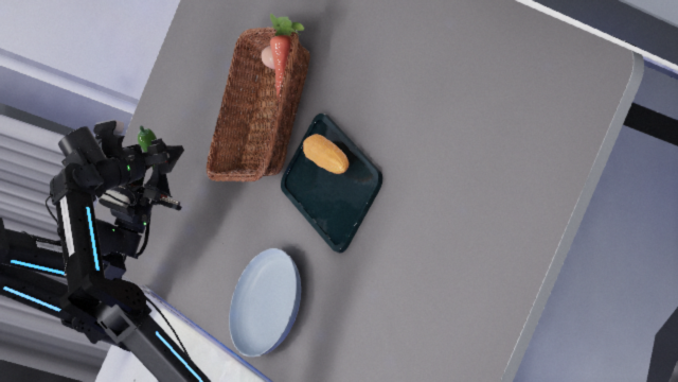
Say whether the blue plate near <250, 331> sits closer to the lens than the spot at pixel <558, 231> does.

No

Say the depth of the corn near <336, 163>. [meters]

Approx. 4.41m

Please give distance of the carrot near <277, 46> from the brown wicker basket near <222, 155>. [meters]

Approx. 0.25m

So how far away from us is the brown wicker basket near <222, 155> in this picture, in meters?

Approx. 4.72m

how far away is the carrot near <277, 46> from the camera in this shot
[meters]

Approx. 4.60m

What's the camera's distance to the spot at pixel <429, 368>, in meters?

Approx. 4.12m

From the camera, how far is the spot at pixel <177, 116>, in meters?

Approx. 4.97m

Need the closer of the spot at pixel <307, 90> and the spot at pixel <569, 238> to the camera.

The spot at pixel <569, 238>

